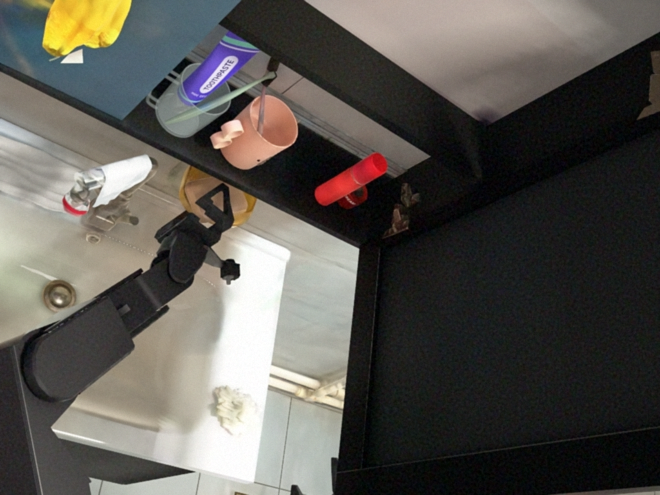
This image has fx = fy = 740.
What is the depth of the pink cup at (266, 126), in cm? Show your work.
Actual size ≈ 12.3 cm
Edges: (226, 159), (289, 108)
Size in pixels = √((289 - 226)² + (159 - 108)²) = 81 px
Depth = focal length × actual size / size in pixels = 740 × 12.3 / 81 = 112.4 cm
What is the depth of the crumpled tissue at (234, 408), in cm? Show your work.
Actual size ≈ 8.5 cm
Edges: (218, 388), (247, 423)
Size in pixels = √((247 - 218)² + (423 - 388)²) = 45 px
Depth = focal length × actual size / size in pixels = 740 × 8.5 / 45 = 139.8 cm
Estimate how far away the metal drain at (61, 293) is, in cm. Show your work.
Actual size ≈ 6.2 cm
Edges: (43, 301), (74, 288)
Size in pixels = √((74 - 43)² + (301 - 288)²) = 34 px
Depth = focal length × actual size / size in pixels = 740 × 6.2 / 34 = 134.9 cm
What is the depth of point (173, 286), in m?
1.12
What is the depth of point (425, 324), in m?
1.05
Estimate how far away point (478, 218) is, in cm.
105.2
